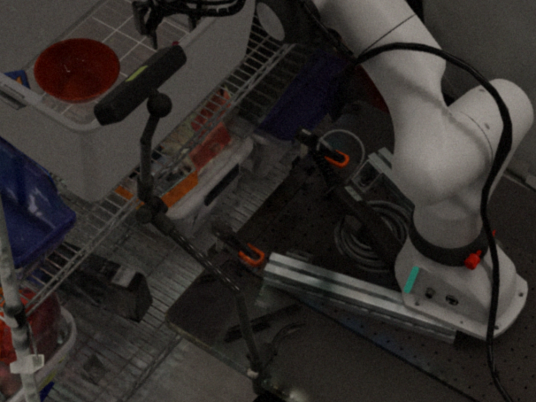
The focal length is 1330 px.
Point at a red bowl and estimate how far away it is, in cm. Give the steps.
Pixel: (71, 71)
Edges: (33, 71), (120, 71)
Size in the image = 120 − 33 = 87 px
Real size ≈ 16.0 cm
Depth = focal length × real size ÷ size in the image = 1330 × 16.0 ÷ 87 = 244.6 cm
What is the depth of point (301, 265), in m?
2.218
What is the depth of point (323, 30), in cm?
195.4
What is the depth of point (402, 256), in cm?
219.8
